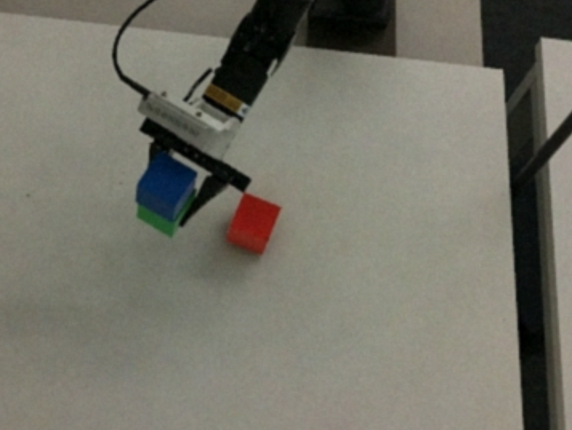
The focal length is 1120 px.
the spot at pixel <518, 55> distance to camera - 2.51 m
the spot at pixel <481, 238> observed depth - 1.48 m
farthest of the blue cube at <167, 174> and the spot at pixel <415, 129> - the spot at pixel <415, 129>
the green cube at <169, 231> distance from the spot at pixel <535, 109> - 0.62 m
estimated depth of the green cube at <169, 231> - 1.32 m
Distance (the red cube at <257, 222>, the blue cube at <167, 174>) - 0.17 m
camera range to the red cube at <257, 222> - 1.38 m
